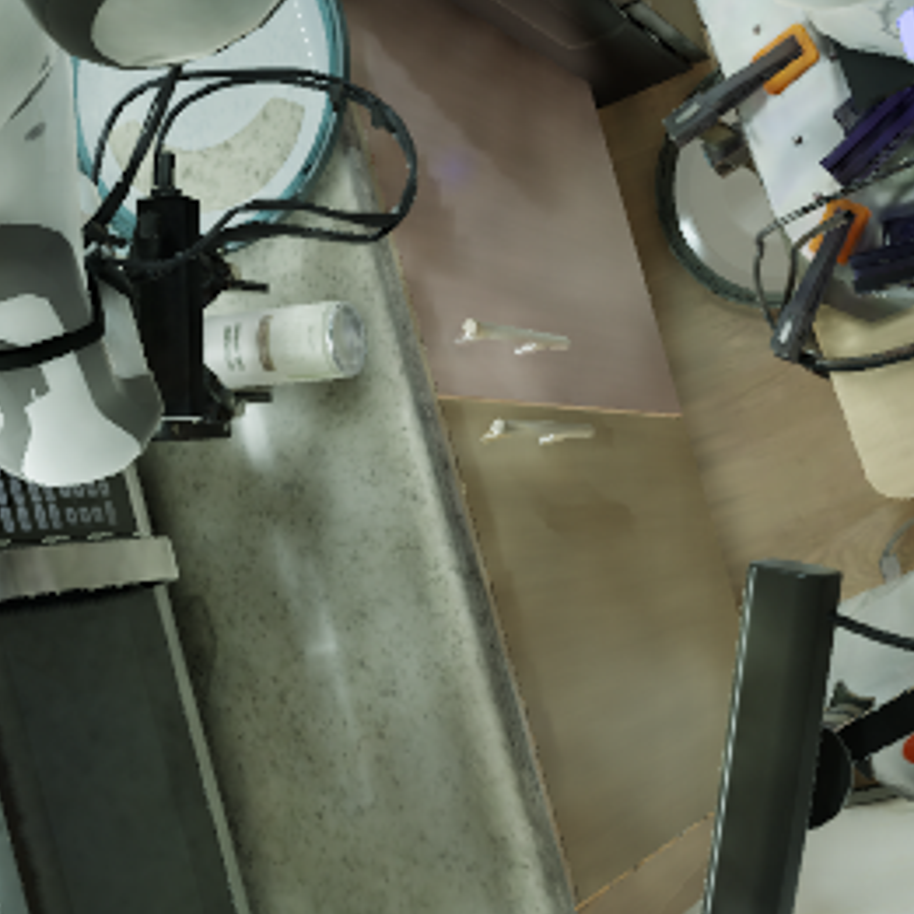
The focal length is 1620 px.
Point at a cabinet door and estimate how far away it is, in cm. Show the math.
Position in the image: (653, 744)
Edges: (561, 409), (679, 834)
Apparent size = sqrt((679 - 561)**2 + (834 - 409)**2) = 441 px
Real size ~ 40.6 cm
Distance from the camera = focal length * real size / apparent size = 1620 * 40.6 / 441 = 149.1 cm
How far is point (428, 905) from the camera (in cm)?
118.6
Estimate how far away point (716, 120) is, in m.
1.09
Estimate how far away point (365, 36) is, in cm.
132.4
